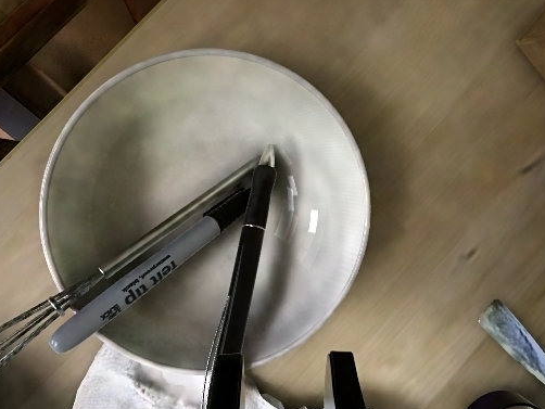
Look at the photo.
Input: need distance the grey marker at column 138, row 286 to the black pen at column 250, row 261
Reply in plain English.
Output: It comes to 50 millimeters.
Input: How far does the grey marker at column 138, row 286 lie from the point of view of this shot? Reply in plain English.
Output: It's roughly 167 millimeters from the lens.
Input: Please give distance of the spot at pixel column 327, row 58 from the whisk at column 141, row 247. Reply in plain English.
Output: Somewhere around 148 millimeters.
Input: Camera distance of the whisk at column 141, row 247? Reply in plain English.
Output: I'd estimate 172 millimeters.
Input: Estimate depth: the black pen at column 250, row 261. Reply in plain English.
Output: Maybe 183 millimeters.
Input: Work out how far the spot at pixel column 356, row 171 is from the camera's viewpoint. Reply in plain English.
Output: It's roughly 185 millimeters from the lens.
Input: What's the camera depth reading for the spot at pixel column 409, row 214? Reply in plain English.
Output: The spot at pixel column 409, row 214 sits about 249 millimeters away.
